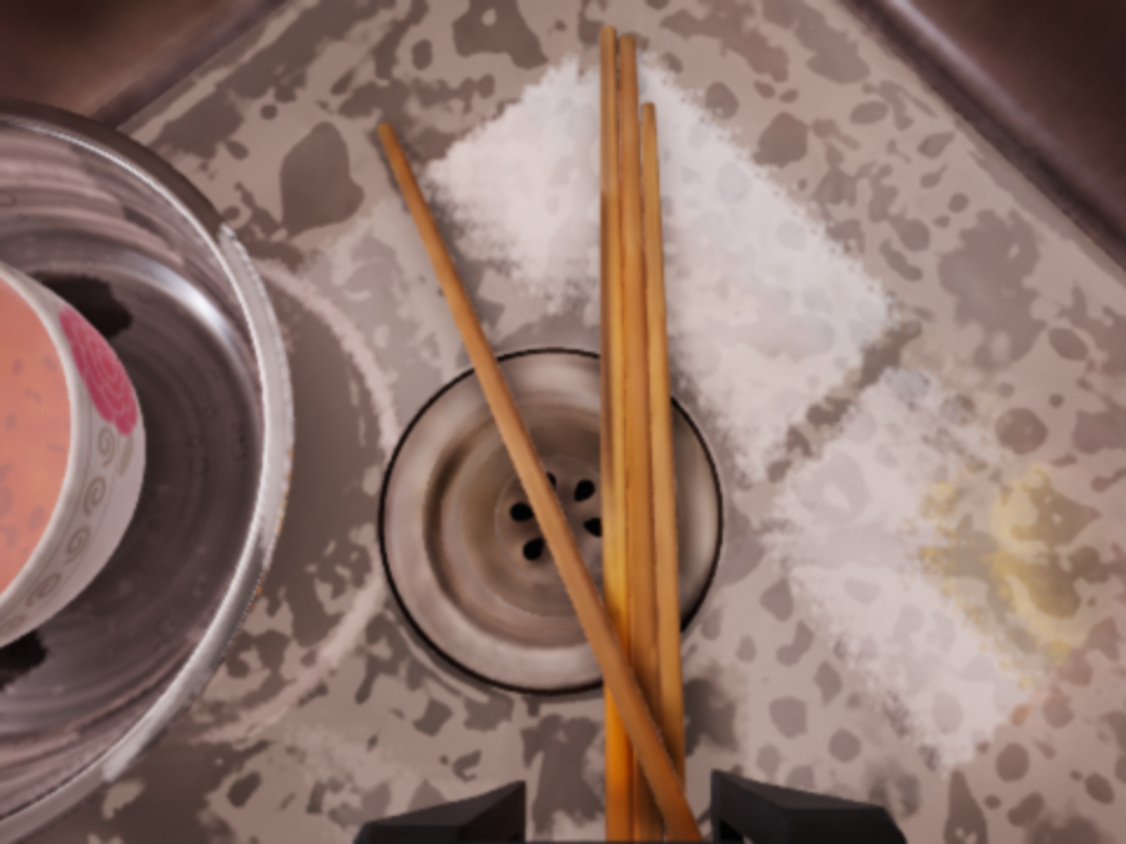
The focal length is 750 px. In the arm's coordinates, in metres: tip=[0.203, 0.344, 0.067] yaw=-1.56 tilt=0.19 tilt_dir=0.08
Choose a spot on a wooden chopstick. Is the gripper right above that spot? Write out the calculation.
Wooden chopstick: pixel (646, 584)
Spot straight below the gripper: (618, 771)
Error right in the picture ≈ 0.009 m
Error up in the picture ≈ 0.056 m
Picture right, in the arm's axes = (cos(yaw), sin(yaw)) = (cos(-1.56), sin(-1.56)) = (0.011, -1.000)
Picture up, in the arm's axes = (-sin(yaw), cos(yaw)) = (1.000, 0.011)
Move = error right * picture right + error up * picture up = 0.009 * (0.011, -1.000) + 0.056 * (1.000, 0.011) = (0.056, -0.008) m
New position = tip + move = (0.203, 0.344) + (0.056, -0.008) = (0.259, 0.336) m
Length of the move = sqrt(0.056^2 + (-0.008)^2) = 0.057 m
Lined up (within 0.02 m)? 0.057 >= 0.02, so no
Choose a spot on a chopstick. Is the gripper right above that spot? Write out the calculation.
Chopstick: pixel (611, 291)
Spot straight below the gripper: (618, 771)
Error right in the picture ≈ -0.002 m
Error up in the picture ≈ 0.152 m
Picture right, in the arm's axes = (cos(yaw), sin(yaw)) = (cos(-1.56), sin(-1.56)) = (0.011, -1.000)
Picture up, in the arm's axes = (-sin(yaw), cos(yaw)) = (1.000, 0.011)
Move = error right * picture right + error up * picture up = -0.002 * (0.011, -1.000) + 0.152 * (1.000, 0.011) = (0.152, 0.004) m
New position = tip + move = (0.203, 0.344) + (0.152, 0.004) = (0.355, 0.348) m
Length of the move = sqrt(0.152^2 + 0.004^2) = 0.152 m
Lined up (within 0.02 m)? 0.152 >= 0.02, so no
